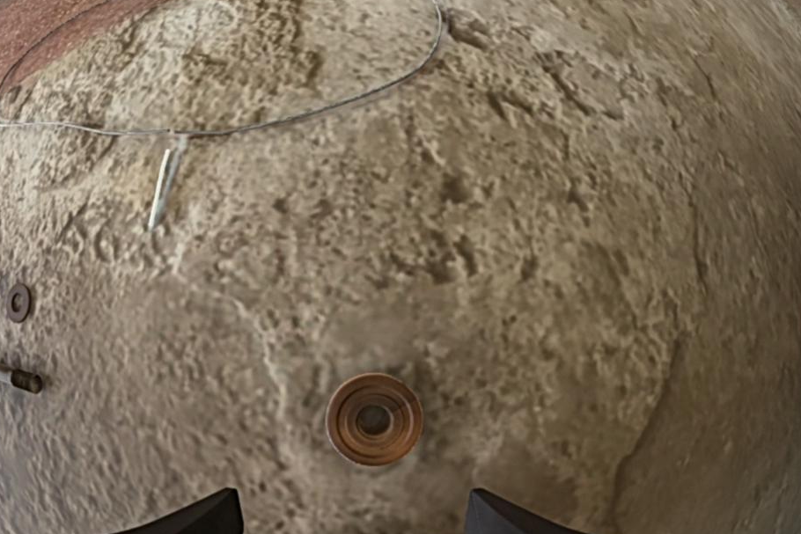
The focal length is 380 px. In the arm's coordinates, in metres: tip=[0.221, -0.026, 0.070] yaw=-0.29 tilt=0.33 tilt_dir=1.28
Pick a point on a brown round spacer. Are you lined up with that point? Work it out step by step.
Brown round spacer: at (385, 434)
Going straight down, the gripper lands at: (354, 450)
Gap right in the image ≈ 0.011 m
Gap up in the image ≈ 0.013 m
Image right, in the arm's axes = (cos(yaw), sin(yaw)) = (cos(-0.29), sin(-0.29)) = (0.958, -0.286)
Image up, in the arm's axes = (-sin(yaw), cos(yaw)) = (0.286, 0.958)
Move = gap right · image right + gap up · image up = 0.011 · (0.958, -0.286) + 0.013 · (0.286, 0.958) = (0.014, 0.009) m
New position = tip + move = (0.221, -0.026) + (0.014, 0.009) = (0.235, -0.017) m
Distance to move = √(0.014² + 0.009²) = 0.017 m
Lined up (within 0.02 m)? 0.017 < 0.02, so yes
